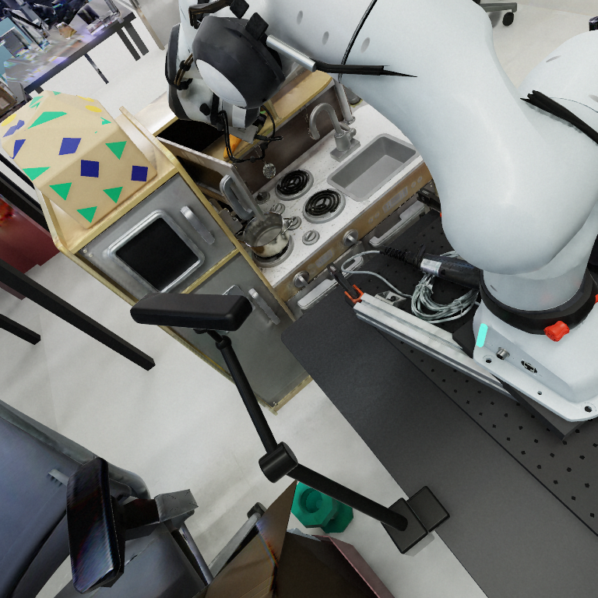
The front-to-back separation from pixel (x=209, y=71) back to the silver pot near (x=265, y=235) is 31.6 in.
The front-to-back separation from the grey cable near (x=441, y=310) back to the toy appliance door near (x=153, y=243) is 5.4 in.
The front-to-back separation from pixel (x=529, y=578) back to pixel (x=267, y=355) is 31.4 in.
